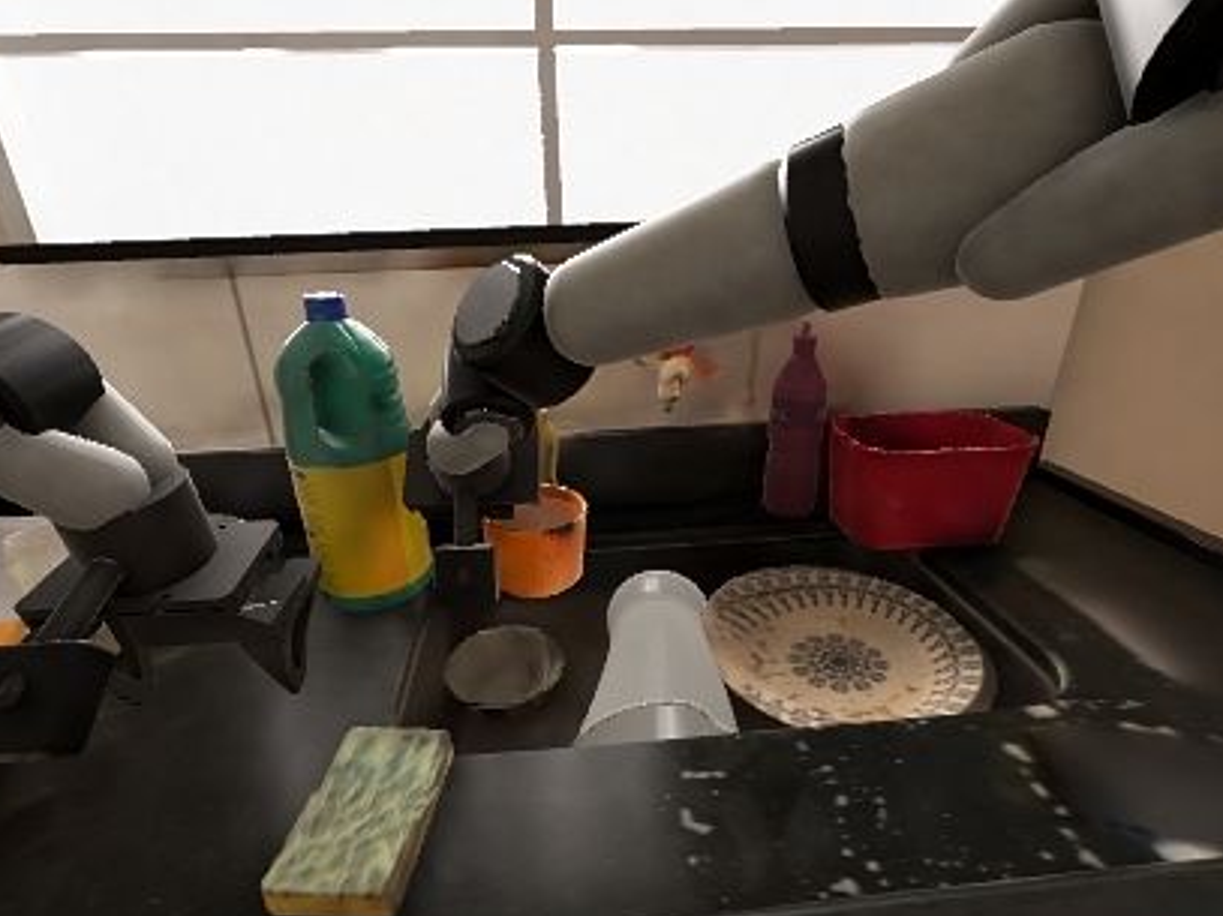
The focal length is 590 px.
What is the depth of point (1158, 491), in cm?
89.1
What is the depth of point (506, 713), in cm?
61.4
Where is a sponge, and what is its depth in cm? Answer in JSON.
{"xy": [344, 818], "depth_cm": 34.5}
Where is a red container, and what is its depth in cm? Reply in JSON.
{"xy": [939, 470], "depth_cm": 60.4}
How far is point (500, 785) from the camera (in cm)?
38.7
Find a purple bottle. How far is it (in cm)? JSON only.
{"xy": [788, 482], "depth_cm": 71.0}
